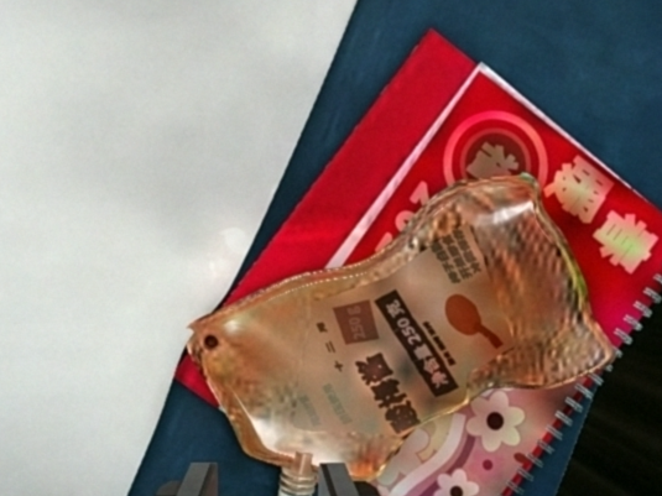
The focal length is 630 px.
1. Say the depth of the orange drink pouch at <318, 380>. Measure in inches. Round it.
The camera is 12in from the orange drink pouch at <318, 380>.
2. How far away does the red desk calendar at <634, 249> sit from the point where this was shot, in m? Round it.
Close to 0.33m.
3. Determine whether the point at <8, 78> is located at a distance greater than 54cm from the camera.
No
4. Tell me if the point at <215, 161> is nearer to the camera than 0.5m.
Yes
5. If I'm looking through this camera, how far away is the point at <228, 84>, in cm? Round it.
Its depth is about 29cm.
